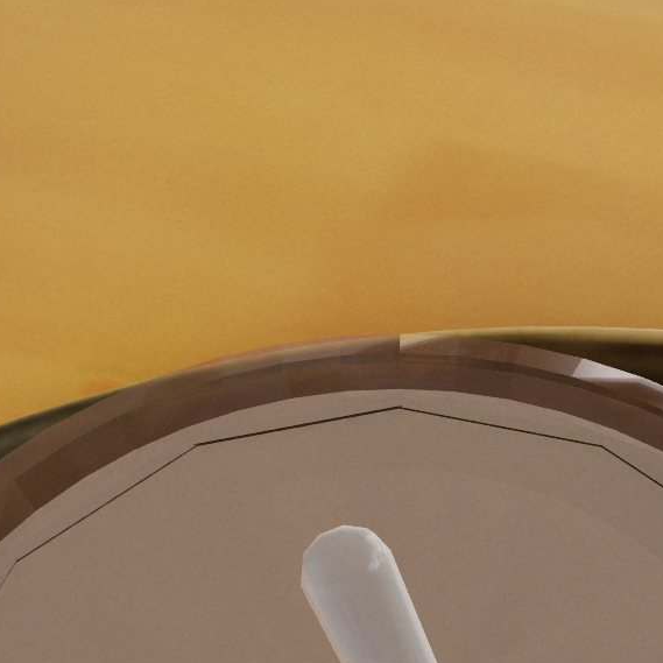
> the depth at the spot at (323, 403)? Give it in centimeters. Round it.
11 cm
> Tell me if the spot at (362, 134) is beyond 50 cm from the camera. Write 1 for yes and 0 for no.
0
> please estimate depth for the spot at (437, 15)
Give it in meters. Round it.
0.33 m
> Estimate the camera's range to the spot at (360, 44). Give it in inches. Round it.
13 in
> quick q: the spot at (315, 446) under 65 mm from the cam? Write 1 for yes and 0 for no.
0
